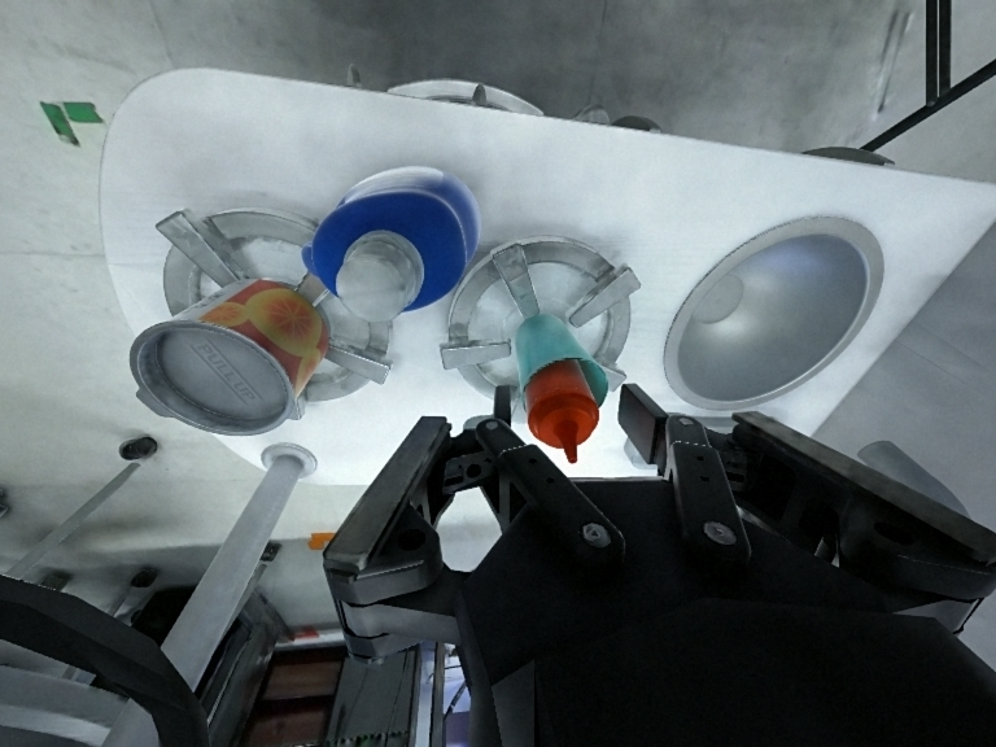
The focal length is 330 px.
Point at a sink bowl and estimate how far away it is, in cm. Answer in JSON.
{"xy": [791, 284], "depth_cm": 29.3}
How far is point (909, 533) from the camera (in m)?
0.071
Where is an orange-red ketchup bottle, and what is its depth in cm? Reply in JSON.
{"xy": [559, 426], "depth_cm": 15.4}
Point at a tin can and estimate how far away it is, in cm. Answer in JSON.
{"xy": [283, 324], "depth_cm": 16.7}
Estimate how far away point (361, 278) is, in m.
0.090
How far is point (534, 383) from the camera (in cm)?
17.0
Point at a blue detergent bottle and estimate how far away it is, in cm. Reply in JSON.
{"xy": [445, 241], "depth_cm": 11.9}
